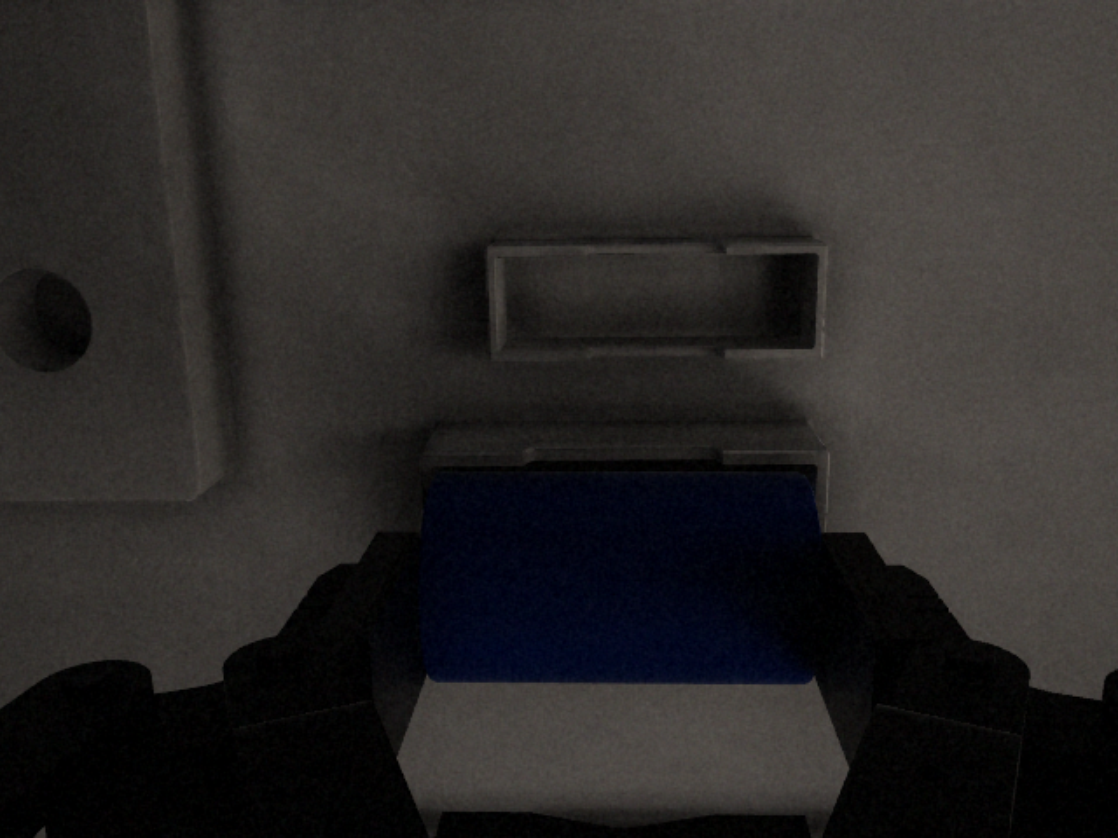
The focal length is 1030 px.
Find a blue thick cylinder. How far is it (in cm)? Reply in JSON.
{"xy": [654, 618], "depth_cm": 14.5}
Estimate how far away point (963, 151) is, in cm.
17.0
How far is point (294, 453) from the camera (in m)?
0.19
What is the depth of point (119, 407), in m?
0.17
